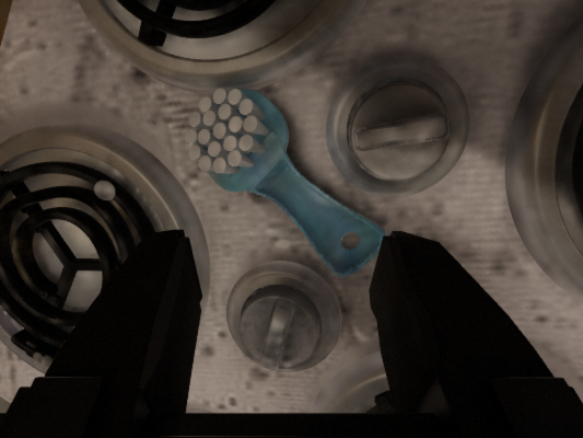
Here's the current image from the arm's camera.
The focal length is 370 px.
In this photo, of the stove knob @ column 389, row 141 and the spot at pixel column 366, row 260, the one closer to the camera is the stove knob @ column 389, row 141.
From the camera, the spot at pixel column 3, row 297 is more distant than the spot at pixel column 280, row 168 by 32 millimetres.
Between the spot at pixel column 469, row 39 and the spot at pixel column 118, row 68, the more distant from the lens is the spot at pixel column 118, row 68.
